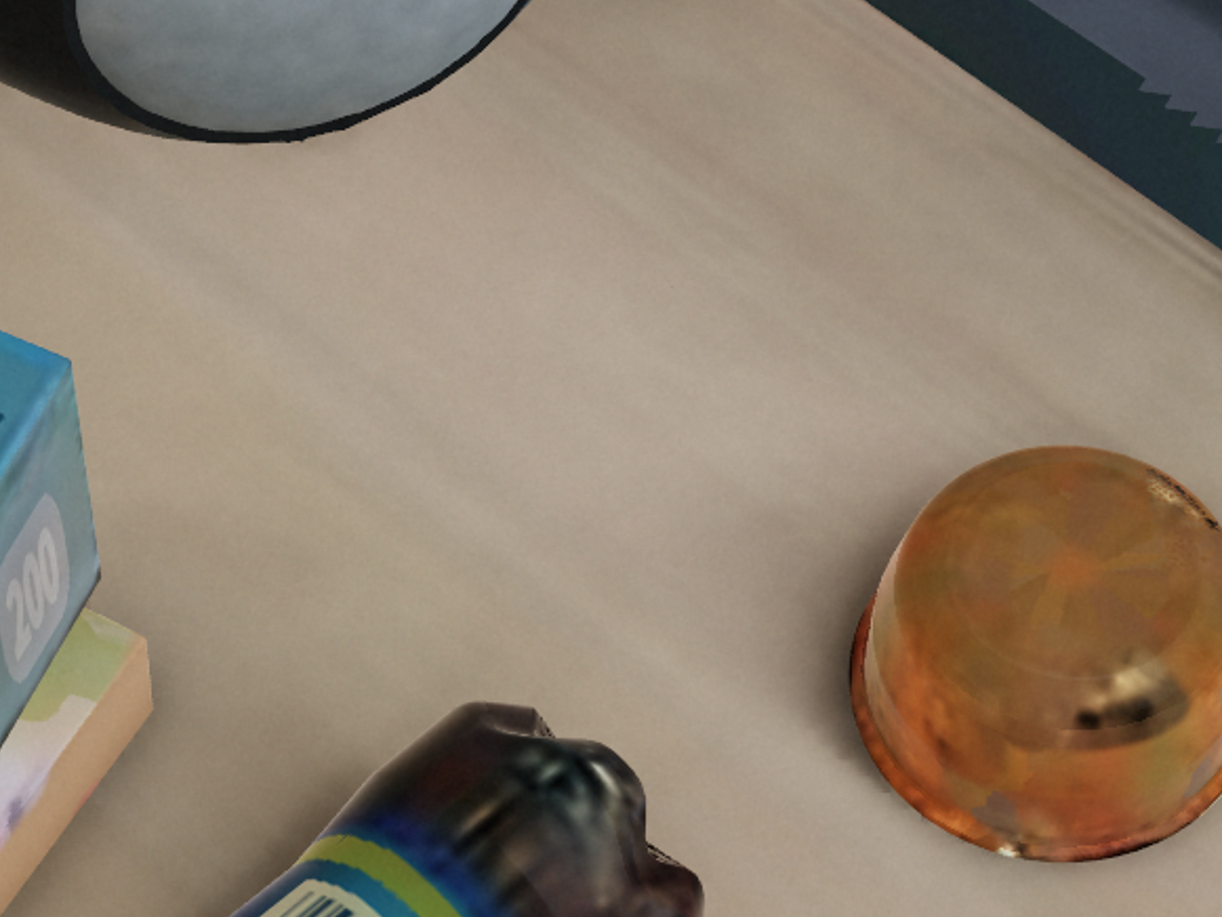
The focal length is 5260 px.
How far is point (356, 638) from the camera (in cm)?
102.7
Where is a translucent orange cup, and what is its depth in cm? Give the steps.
Pixel: (995, 608)
Edge pixels: (1053, 445), (1053, 861)
Span in pixels = 861 - 445 = 416 px
Real span ~ 7.9 cm
Distance = focal length * real span / span in pixels = 5260 * 7.9 / 416 = 99.9 cm
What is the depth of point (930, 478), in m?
1.04
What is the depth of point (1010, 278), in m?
1.07
